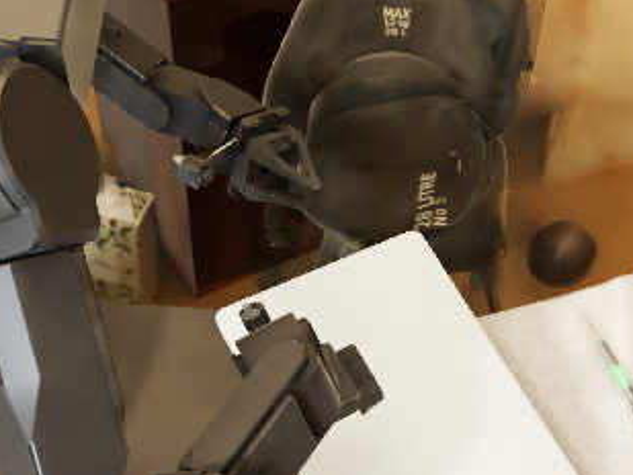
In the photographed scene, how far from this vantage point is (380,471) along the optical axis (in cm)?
133.6

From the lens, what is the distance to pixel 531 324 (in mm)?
1460

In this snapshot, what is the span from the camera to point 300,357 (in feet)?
3.610

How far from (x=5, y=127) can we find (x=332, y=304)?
58.3cm

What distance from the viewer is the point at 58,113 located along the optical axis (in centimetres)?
99.6

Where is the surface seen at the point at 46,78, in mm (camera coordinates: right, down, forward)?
(-196, -114, 993)

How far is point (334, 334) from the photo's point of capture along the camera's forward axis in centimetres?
142.8

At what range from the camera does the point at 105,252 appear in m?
2.231

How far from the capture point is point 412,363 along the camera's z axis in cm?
140.7

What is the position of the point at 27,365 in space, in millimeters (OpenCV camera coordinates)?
(-204, 91, 949)

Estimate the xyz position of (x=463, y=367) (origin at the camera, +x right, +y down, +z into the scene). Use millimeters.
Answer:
(156, 137, 1403)

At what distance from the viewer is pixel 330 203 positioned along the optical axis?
71.89 inches

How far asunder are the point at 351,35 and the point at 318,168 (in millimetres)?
183

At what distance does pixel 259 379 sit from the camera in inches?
43.17
